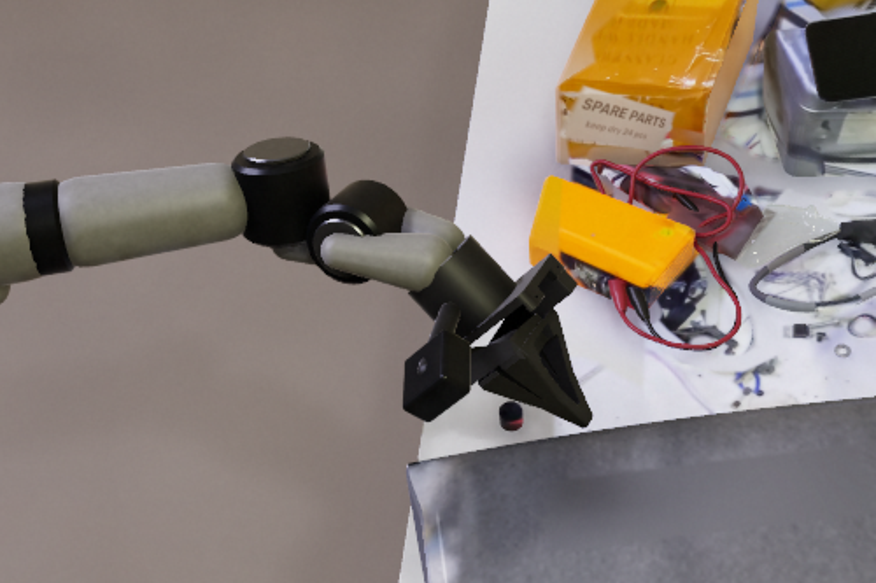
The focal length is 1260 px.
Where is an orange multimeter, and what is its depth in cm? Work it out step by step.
Location: (635, 238)
Opposite edges: (534, 219), (677, 273)
Span in pixels = √((677 - 534)² + (273 - 219)²) = 153 px
Actual span ≈ 12.0 cm
Distance = focal length · actual span / span in pixels = 1260 · 12.0 / 153 = 98.8 cm
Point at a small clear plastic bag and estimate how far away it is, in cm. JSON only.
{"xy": [782, 219], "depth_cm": 99.4}
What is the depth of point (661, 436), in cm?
81.4
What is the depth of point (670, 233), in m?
0.98
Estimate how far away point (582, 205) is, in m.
1.01
